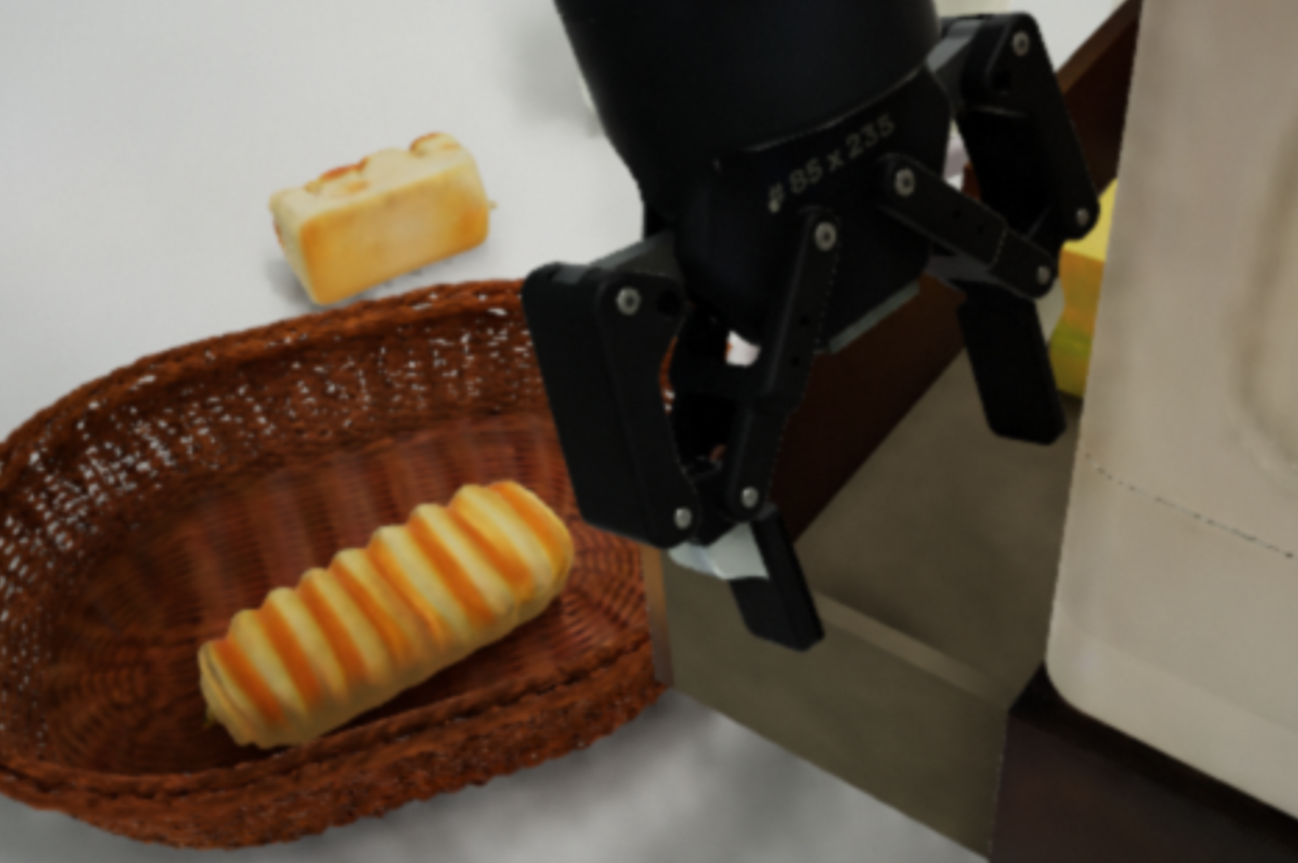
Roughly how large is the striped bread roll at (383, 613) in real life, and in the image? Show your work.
Physical span: about 15.5 cm
Edge pixels: (203, 715), (556, 517)
Apparent span = sqrt((556 - 203)^2 + (715 - 517)^2) = 405 px
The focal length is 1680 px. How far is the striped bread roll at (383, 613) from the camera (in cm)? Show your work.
Depth = focal length * physical span / apparent span = 1680 * 15.5 / 405 = 64.3 cm
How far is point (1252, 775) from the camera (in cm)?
37.3
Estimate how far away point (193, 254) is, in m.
0.890
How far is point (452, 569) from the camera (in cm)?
65.9
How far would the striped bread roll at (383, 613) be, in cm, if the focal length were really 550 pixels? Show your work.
Depth = focal length * physical span / apparent span = 550 * 15.5 / 405 = 21.0 cm
